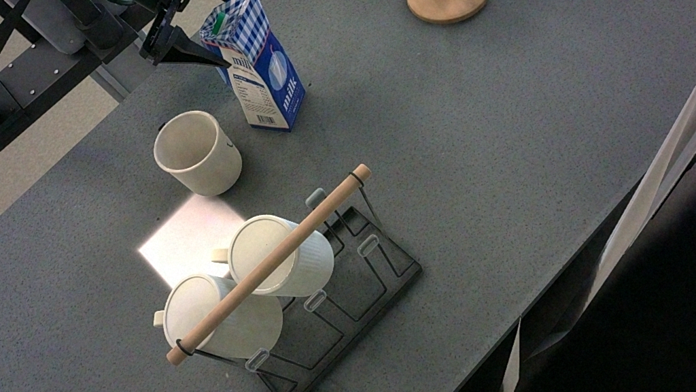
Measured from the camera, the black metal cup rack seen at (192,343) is 0.47 m away.
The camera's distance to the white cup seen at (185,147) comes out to 0.76 m.
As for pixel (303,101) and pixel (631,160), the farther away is pixel (303,101).
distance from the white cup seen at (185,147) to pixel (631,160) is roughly 0.59 m
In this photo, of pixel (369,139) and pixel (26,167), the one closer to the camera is pixel (369,139).
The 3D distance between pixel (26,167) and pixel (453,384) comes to 2.08 m.
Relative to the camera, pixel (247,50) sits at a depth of 0.62 m.
